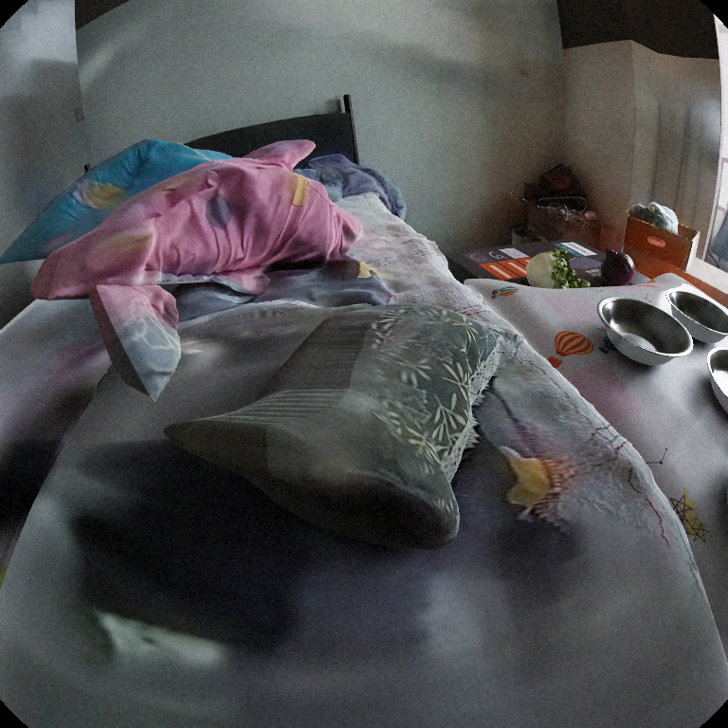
**Question:** Compare the red onion at (611, 273) with the pillow at (314, 441): which one is closer to the camera?
[a] the red onion
[b] the pillow
**Answer:** b

**Question:** Compare the spot at pixel (126, 159) with the steel bowl at (645, 336): which one is closer to the camera?
[a] the spot at pixel (126, 159)
[b] the steel bowl at (645, 336)
**Answer:** b

**Question:** Compare the spot at pixel (254, 263) with the pink quilt at (153, 235): which one is closer to the camera?
[a] the pink quilt at (153, 235)
[b] the spot at pixel (254, 263)
**Answer:** a

**Question:** Compare the spot at pixel (493, 354) with the spot at pixel (378, 290): which one is closer to the camera?
[a] the spot at pixel (493, 354)
[b] the spot at pixel (378, 290)
**Answer:** a

**Question:** Compare the spot at pixel (314, 443) with the spot at pixel (407, 60): which one is closer to the camera?
[a] the spot at pixel (407, 60)
[b] the spot at pixel (314, 443)
**Answer:** b

**Question:** The pink quilt at (153, 235) is how far from the steel bowl at (645, 336)?
[a] 69.6 cm
[b] 33.2 cm
**Answer:** a

**Question:** The spot at pixel (231, 574) — depth?
[a] 8.4 cm
[b] 18.2 cm
**Answer:** b

